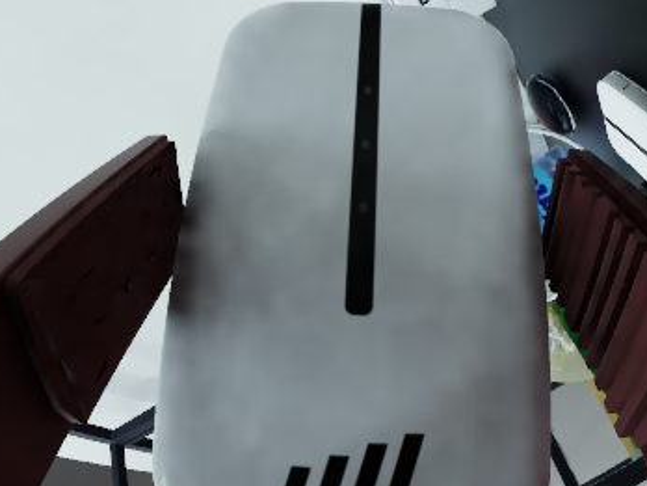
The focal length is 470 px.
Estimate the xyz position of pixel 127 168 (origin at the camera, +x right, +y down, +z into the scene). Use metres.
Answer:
(-0.029, -0.011, 0.063)

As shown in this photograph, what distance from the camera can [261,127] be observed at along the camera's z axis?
8.0 cm

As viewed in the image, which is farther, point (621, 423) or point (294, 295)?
point (294, 295)

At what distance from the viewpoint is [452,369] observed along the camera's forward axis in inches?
2.51

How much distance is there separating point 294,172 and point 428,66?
34mm

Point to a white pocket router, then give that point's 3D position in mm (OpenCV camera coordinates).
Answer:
(318, 166), at (-1, -13, 76)

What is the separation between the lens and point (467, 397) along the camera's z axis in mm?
62

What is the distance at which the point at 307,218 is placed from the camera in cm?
7.3

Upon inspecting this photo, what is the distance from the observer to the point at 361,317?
6.7cm

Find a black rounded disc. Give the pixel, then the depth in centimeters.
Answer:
(553,110), 31.0 centimeters

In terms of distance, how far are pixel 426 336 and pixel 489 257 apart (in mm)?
16

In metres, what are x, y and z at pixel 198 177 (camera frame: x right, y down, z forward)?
(-0.022, -0.011, 0.078)

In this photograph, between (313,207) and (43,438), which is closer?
(43,438)

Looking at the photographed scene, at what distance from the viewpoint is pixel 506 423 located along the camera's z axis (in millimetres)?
60

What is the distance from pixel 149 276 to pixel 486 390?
0.053 metres

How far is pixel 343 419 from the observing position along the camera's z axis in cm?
6.2

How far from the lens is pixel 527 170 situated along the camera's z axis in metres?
0.075

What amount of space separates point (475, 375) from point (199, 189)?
0.053 meters
